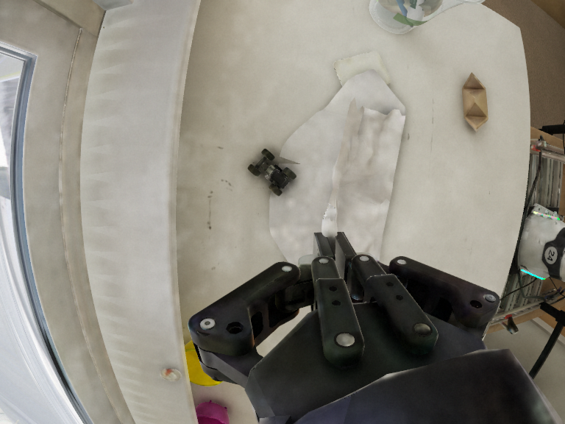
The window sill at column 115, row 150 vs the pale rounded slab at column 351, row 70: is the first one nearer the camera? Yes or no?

Yes.

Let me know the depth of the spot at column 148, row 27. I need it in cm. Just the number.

14.1

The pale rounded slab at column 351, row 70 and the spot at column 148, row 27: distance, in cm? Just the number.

18.1

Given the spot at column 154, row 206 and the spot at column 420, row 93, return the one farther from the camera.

spot at column 420, row 93

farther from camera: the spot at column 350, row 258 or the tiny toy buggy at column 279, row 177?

tiny toy buggy at column 279, row 177

